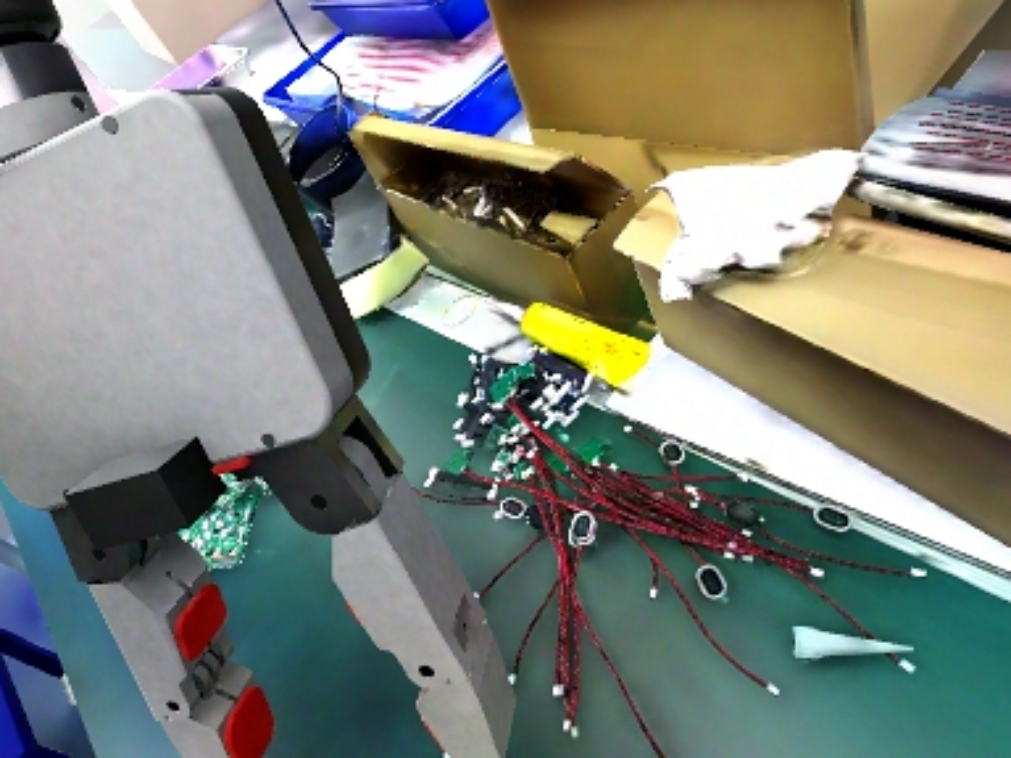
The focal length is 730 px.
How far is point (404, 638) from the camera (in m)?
0.263
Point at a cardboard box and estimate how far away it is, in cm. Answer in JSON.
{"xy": [1001, 356], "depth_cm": 27.2}
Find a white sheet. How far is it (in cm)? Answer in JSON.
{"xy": [804, 456], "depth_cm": 38.7}
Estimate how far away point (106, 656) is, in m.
0.531
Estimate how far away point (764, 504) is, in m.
0.385
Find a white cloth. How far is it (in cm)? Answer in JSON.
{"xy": [791, 214], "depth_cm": 34.9}
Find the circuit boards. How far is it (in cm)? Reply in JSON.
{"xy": [233, 535], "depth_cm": 54.8}
